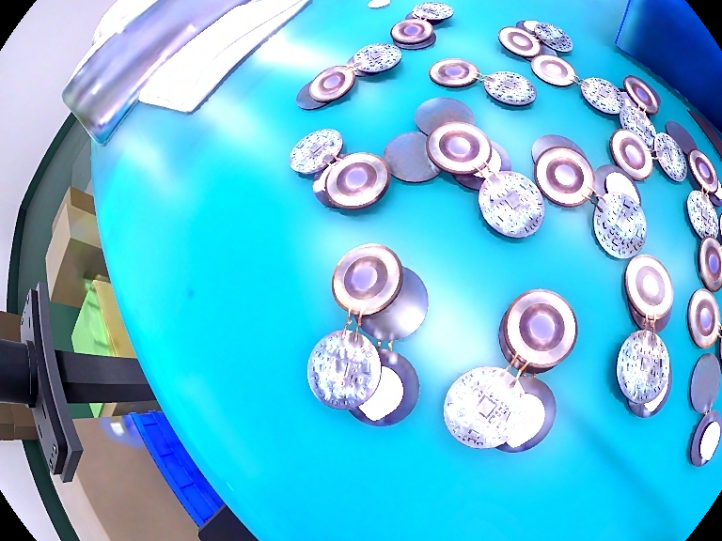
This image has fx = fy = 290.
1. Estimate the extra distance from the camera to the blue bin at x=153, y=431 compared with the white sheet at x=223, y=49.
0.529 m.
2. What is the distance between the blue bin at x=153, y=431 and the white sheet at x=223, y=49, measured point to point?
1.049 m.
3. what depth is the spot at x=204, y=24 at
0.203 m.
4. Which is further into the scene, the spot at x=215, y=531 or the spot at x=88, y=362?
The spot at x=215, y=531.
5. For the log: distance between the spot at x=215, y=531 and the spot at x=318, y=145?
0.795 m.
